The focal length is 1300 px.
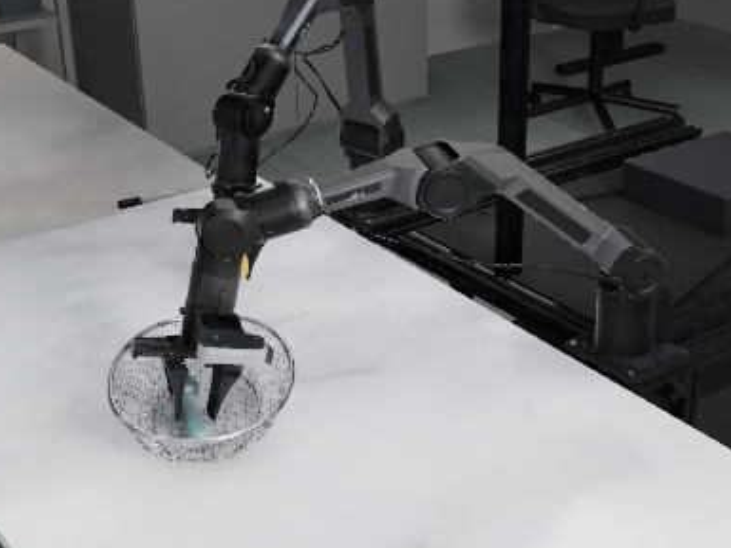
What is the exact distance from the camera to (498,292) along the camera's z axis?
1.927 metres

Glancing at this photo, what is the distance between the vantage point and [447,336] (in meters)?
1.746

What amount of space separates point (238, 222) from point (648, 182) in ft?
3.129

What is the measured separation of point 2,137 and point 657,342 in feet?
4.765

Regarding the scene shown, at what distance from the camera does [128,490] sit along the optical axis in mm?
1434

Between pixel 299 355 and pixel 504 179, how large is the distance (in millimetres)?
386

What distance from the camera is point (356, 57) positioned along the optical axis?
1980mm

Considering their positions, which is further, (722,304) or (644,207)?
(644,207)

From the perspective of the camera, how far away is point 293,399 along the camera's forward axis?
1605mm

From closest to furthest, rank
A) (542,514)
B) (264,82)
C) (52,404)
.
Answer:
(542,514) → (52,404) → (264,82)

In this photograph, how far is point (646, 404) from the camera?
1573 mm

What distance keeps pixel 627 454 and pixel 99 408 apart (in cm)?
63.8

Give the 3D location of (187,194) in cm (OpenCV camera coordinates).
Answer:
(-30.6, -13.7, 223.9)

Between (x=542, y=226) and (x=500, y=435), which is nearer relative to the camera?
(x=500, y=435)

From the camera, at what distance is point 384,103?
6.677 feet

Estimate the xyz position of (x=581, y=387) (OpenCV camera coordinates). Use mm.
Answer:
(271, 143, 1614)

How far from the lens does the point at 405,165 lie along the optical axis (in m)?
1.476

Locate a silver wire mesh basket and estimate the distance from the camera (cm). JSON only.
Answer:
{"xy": [255, 427], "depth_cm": 141.9}
